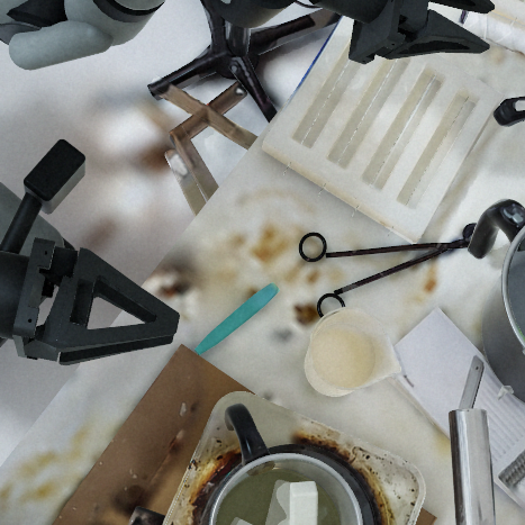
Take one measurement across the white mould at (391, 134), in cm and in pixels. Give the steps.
Physical span ≈ 17.8 cm
Edge pixels: (301, 80), (458, 174)
Span in pixels = √((458 - 301)² + (174 - 80)²) = 183 px
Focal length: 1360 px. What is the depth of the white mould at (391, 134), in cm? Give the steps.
Distance = focal length × physical span / span in pixels = 1360 × 17.8 / 183 = 132.3 cm
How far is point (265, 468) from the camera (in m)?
1.114
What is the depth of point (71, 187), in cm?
94.3
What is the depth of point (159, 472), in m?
1.243
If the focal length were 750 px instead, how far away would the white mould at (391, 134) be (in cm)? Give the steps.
Distance = focal length × physical span / span in pixels = 750 × 17.8 / 183 = 73.0 cm
